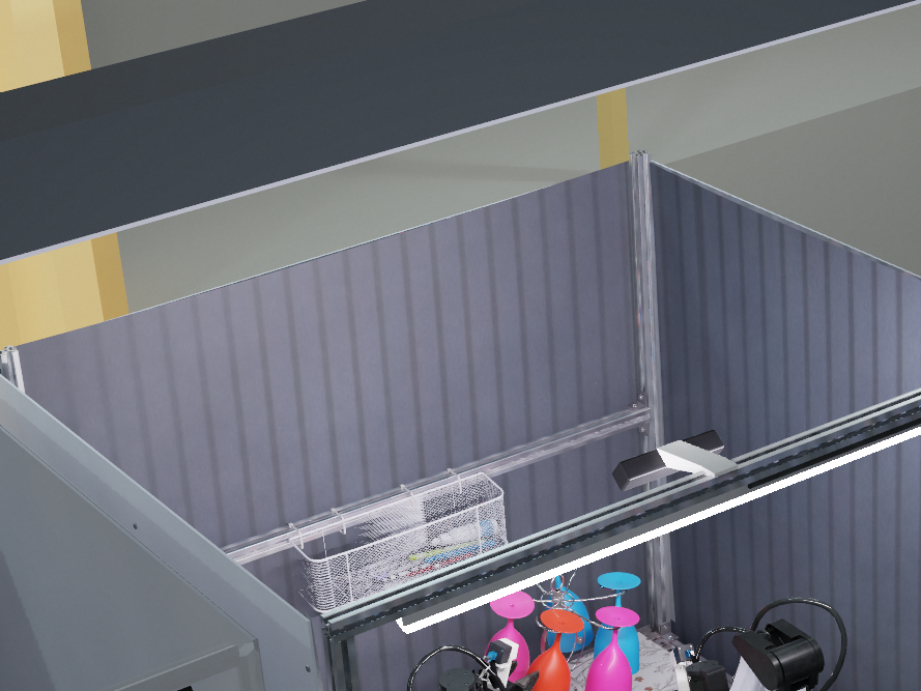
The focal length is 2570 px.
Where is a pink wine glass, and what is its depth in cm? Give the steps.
Position in the image: (599, 684)
Opposite edges: (588, 671), (631, 671)
Apparent span = 631 - 588 = 43 px
Real span ~ 7.4 cm
Depth = focal length * real span / apparent span = 2570 * 7.4 / 43 = 442.3 cm
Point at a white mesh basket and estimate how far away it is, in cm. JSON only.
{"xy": [423, 538], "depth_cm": 454.1}
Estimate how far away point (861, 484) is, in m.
4.30
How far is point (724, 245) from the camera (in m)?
4.42
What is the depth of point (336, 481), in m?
4.45
